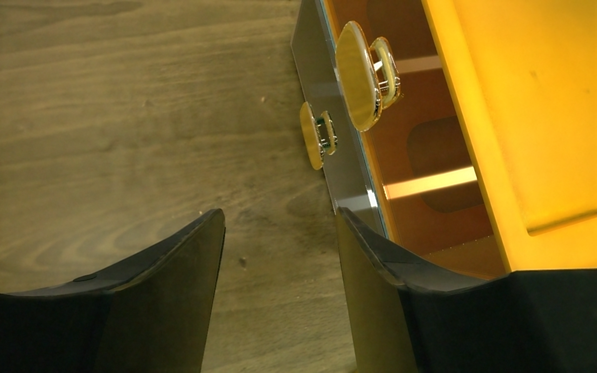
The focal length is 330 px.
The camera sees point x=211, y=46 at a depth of 0.241m.
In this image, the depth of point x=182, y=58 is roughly 0.236m.
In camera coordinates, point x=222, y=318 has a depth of 0.215m.
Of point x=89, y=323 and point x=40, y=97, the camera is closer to point x=89, y=323.
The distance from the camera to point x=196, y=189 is 0.224m.
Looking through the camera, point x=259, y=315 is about 0.218m away.
